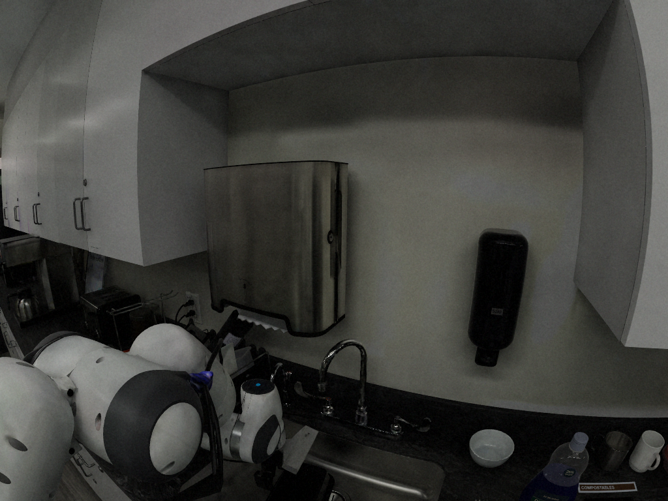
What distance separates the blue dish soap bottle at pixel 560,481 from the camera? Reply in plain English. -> It's roughly 14.2in from the lens.
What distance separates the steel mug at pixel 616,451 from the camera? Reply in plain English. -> It's roughly 18.5in from the lens.
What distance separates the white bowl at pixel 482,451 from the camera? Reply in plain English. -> It's roughly 26.2in from the lens.
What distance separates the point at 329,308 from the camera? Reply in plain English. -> It's roughly 27.6in from the lens.
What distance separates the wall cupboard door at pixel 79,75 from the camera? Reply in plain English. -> It's roughly 31.8in from the lens.
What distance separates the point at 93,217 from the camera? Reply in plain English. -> It's roughly 32.8in from the lens.
